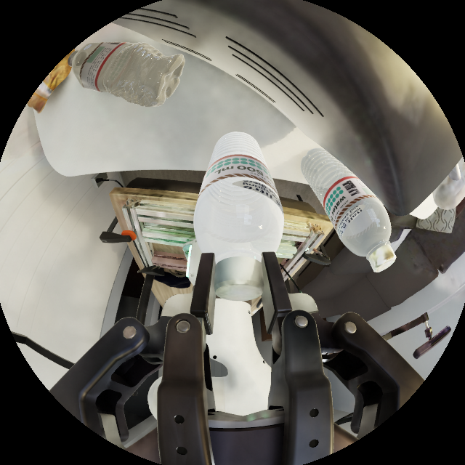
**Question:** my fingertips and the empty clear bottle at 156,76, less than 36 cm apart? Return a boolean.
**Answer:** True

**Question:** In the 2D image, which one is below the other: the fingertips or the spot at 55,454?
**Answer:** The spot at 55,454

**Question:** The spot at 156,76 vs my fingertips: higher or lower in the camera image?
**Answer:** Higher

